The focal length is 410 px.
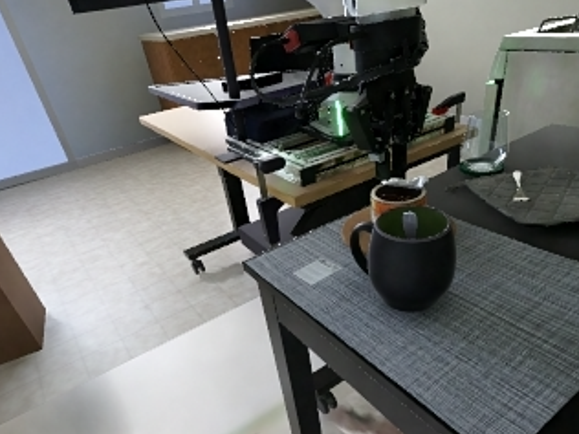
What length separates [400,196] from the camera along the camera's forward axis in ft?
2.27

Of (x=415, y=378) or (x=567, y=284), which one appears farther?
(x=567, y=284)

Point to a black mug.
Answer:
(404, 284)

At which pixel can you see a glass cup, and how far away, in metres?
(486,156), 0.811 metres

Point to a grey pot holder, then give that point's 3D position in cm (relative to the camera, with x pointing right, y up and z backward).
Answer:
(570,200), at (46.6, 1.9, -66.8)

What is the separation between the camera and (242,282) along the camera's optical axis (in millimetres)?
1926

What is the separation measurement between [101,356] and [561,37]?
1.82 metres

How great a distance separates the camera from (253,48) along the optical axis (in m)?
1.33

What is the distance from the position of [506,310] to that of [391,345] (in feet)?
0.50

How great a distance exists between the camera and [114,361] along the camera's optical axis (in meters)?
1.56

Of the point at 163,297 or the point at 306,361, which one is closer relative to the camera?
the point at 306,361

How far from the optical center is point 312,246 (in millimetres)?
675

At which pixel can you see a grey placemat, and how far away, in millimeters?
(497, 367), 398 millimeters

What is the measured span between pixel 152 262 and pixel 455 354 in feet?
6.58

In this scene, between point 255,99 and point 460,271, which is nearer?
point 460,271

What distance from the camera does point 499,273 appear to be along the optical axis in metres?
0.54

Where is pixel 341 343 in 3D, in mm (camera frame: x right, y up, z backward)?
(64, -154, -467)

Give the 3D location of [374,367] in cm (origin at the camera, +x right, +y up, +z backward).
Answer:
(9.5, -16.8, -42.6)

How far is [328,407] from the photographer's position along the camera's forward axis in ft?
3.85

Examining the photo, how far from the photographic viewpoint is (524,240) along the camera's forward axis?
0.61m

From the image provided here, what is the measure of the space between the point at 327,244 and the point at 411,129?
223 millimetres
